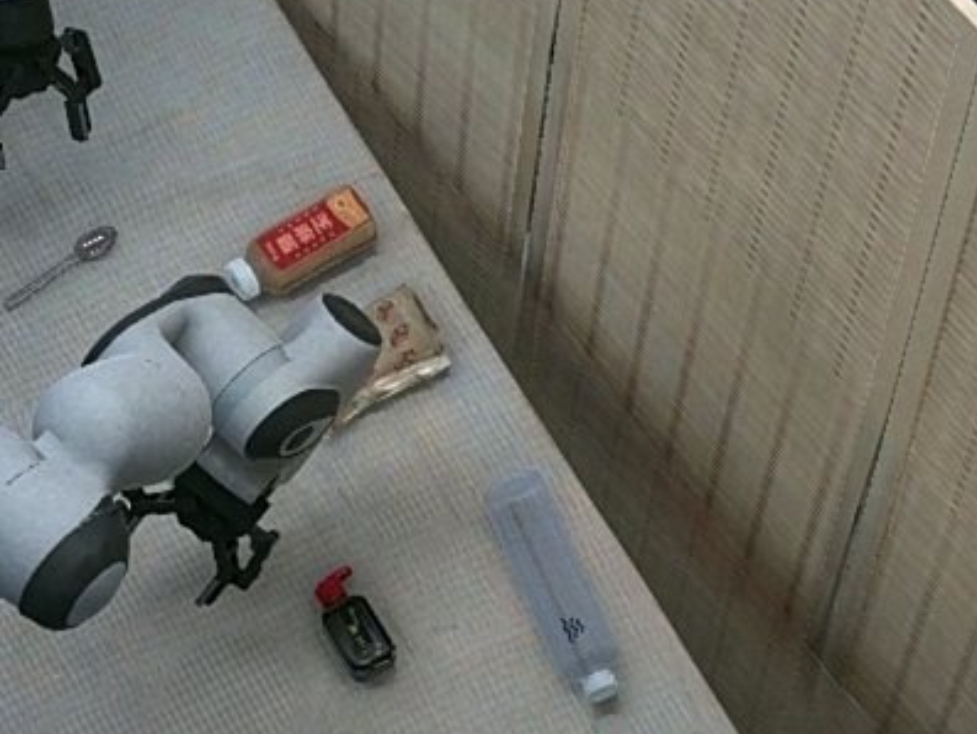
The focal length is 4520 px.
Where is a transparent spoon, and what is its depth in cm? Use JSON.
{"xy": [89, 247], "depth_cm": 445.9}
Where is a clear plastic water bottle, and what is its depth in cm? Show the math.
Location: (532, 548)
Edge pixels: (505, 475), (594, 672)
Size in the image = √((594 − 505)² + (672 − 475)²) = 216 px
Physical size ≈ 21.2 cm
Distance = focal length × physical size ÷ size in the image = 4520 × 21.2 ÷ 216 = 443.6 cm
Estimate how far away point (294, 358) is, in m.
3.972
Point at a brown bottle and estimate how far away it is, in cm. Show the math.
Location: (335, 217)
Edge pixels: (253, 271), (368, 207)
Size in the image = √((368 − 253)² + (271 − 207)²) = 132 px
Physical size ≈ 13.0 cm
Distance = focal length × physical size ÷ size in the image = 4520 × 13.0 ÷ 132 = 445.2 cm
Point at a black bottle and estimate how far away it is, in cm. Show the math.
Location: (343, 619)
Edge pixels: (336, 601), (380, 674)
Size in the image = √((380 − 336)² + (674 − 601)²) = 85 px
Physical size ≈ 8.2 cm
Distance = focal length × physical size ÷ size in the image = 4520 × 8.2 ÷ 85 = 436.0 cm
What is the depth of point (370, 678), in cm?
427.4
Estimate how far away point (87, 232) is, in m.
4.459
